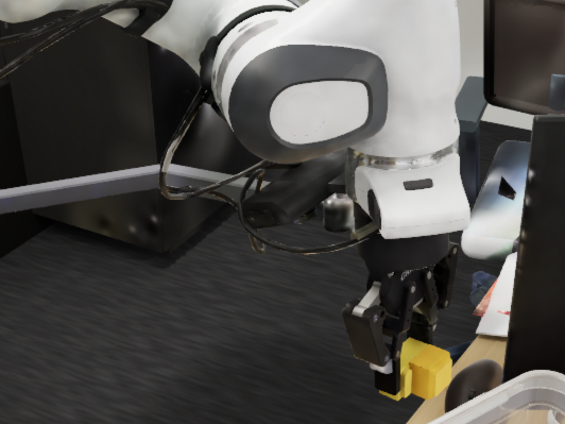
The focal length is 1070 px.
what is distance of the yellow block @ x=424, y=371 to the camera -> 0.91 meters
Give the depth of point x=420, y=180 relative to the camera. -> 0.79 meters
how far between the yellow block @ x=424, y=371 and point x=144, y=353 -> 1.90 meters
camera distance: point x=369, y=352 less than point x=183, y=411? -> yes
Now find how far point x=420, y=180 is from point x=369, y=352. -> 0.16 meters
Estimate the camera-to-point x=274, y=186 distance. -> 0.86 meters
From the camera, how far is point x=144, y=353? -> 2.73 meters
